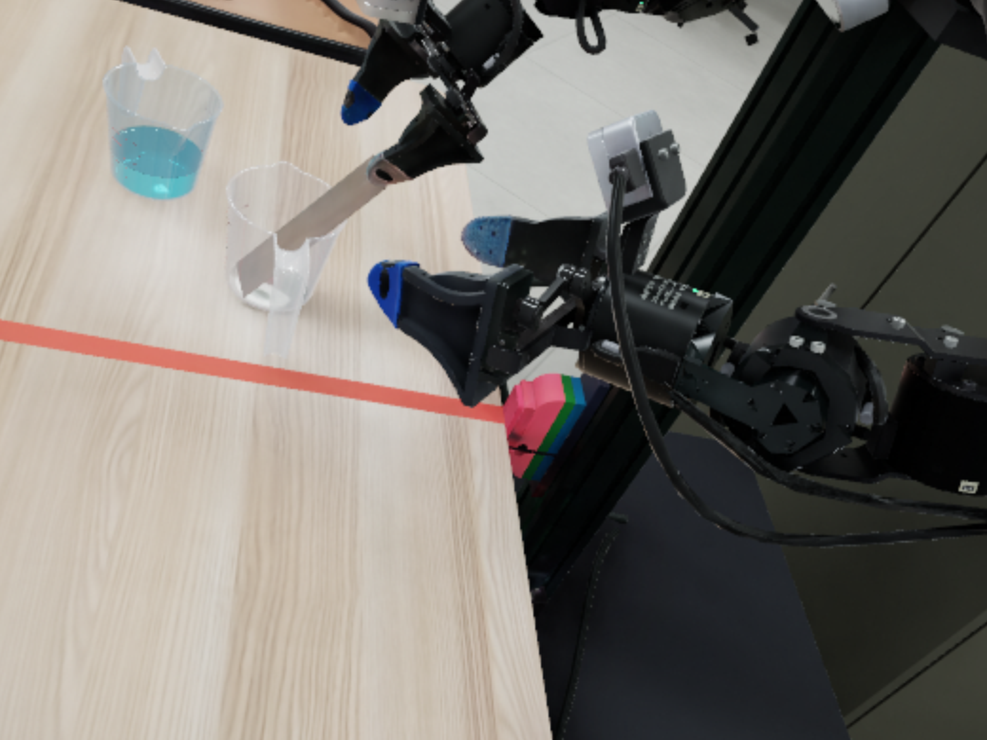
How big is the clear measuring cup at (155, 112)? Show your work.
True size: about 11.8 cm
Endpoints: (129, 193), (172, 64)
Size in pixels = sqrt((172 - 129)^2 + (193 - 64)^2) = 136 px
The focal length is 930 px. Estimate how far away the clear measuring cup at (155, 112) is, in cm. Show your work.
Distance from the camera = focal length * true size / size in pixels = 930 * 11.8 / 136 = 80.7 cm
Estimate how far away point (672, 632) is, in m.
0.97
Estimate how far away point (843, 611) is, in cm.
121.0
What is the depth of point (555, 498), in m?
0.80
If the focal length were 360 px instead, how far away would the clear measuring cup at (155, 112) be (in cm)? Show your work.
Distance from the camera = focal length * true size / size in pixels = 360 * 11.8 / 136 = 31.2 cm
